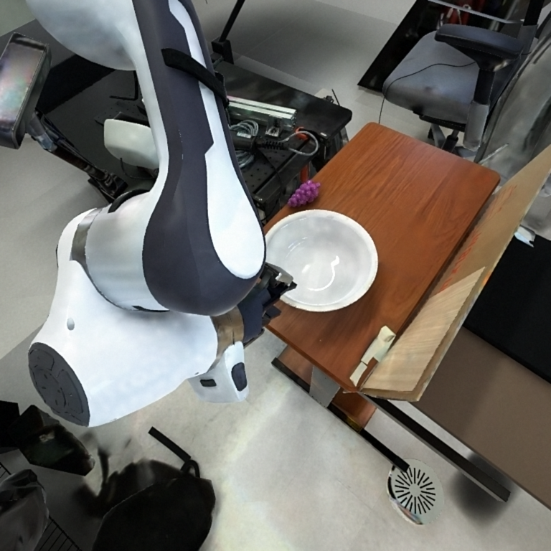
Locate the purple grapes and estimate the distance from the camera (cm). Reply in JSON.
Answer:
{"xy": [303, 193], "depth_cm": 67.7}

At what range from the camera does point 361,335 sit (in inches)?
21.87

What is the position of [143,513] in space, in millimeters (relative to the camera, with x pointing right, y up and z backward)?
(-397, -713, -949)

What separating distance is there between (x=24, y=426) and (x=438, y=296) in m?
1.396

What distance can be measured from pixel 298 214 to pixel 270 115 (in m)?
0.405

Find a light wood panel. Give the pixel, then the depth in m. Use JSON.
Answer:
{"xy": [417, 343], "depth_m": 0.456}

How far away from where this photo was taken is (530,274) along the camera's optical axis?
0.701 m

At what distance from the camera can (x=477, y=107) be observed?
104.6cm

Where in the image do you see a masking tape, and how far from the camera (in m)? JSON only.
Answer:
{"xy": [379, 351], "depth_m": 0.537}

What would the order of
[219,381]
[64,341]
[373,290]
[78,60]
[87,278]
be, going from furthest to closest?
[78,60] → [373,290] → [219,381] → [87,278] → [64,341]

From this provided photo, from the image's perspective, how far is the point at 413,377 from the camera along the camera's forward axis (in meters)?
0.392

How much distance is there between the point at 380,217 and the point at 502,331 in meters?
0.339

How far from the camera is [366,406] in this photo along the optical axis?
3.716 ft

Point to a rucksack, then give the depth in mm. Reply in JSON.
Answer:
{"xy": [126, 526], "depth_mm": 913}

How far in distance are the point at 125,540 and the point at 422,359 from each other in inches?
39.70

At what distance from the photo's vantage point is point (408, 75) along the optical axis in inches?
47.94

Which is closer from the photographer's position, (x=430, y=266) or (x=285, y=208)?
(x=430, y=266)

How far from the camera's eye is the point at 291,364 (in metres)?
1.223

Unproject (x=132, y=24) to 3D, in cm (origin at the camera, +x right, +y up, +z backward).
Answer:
(-9.4, 16.5, -20.8)

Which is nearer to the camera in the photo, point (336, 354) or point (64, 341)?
point (64, 341)

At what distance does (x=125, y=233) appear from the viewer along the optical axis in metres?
0.211
